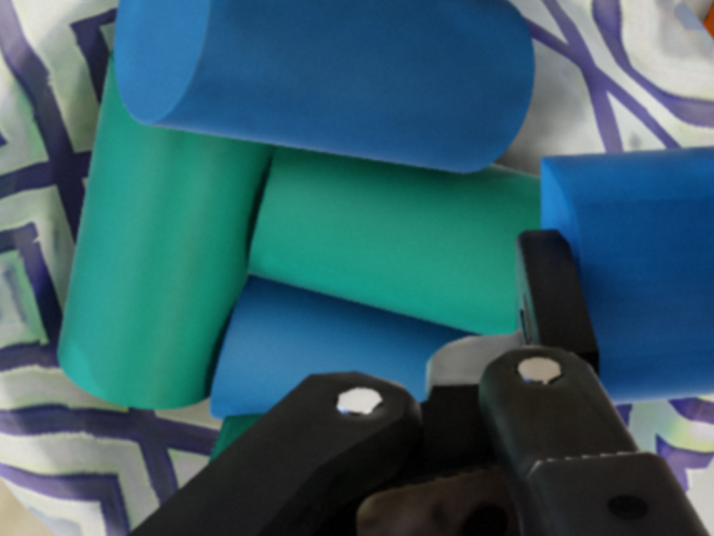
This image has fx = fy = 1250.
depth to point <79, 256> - 8.7 inches
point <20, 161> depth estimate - 8.7 inches
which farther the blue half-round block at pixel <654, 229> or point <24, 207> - Point <24, 207>
